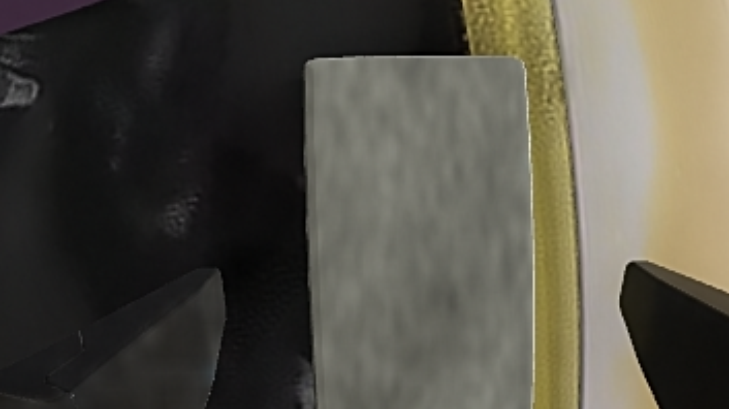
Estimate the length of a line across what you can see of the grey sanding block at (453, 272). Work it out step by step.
Actual size ~ 5.1 cm
Edges: (308, 277), (534, 270)
Apparent size = sqrt((534 - 308)**2 + (277 - 270)**2) = 226 px
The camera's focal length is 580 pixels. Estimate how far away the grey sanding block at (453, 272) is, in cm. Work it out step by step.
Depth = focal length * actual size / apparent size = 580 * 5.1 / 226 = 13.1 cm
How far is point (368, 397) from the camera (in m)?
0.13
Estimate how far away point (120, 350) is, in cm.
6.8
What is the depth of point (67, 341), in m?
0.07
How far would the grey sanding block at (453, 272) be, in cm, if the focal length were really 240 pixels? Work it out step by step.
Depth = focal length * actual size / apparent size = 240 * 5.1 / 226 = 5.4 cm
